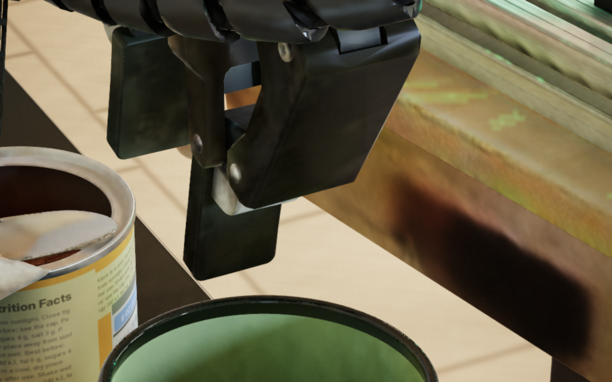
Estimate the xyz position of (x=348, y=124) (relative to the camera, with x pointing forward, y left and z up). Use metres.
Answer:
(0.466, -0.009, 0.014)

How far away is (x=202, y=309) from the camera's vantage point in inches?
23.96

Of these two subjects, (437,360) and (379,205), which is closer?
(379,205)

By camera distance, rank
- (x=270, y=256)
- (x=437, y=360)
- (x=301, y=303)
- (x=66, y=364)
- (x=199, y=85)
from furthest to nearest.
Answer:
1. (x=437, y=360)
2. (x=66, y=364)
3. (x=301, y=303)
4. (x=270, y=256)
5. (x=199, y=85)

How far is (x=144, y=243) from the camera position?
0.849 metres

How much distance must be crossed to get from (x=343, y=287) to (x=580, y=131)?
125.8cm

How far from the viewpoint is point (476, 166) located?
95.4 centimetres

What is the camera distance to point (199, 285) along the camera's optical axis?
82.3cm

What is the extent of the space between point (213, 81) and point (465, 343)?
1645 millimetres

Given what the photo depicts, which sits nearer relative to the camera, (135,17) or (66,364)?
(135,17)

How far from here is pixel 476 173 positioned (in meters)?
0.956

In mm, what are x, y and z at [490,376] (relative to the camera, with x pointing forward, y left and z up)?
(2068, -169, -170)

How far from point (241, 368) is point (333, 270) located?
1598mm

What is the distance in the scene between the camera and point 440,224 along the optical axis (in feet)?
3.273

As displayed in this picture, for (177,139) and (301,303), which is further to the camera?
(301,303)

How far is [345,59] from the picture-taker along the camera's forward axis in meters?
0.444

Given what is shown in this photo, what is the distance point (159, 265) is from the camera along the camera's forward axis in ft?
2.738

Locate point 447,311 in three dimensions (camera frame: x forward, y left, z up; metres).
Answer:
(2.162, -0.136, -0.116)

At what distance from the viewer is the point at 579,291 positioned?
934mm

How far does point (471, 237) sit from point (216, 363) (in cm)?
37.1

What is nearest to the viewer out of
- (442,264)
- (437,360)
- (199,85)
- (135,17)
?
(135,17)

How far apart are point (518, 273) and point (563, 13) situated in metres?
0.113

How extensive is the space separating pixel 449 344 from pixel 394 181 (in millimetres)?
1113
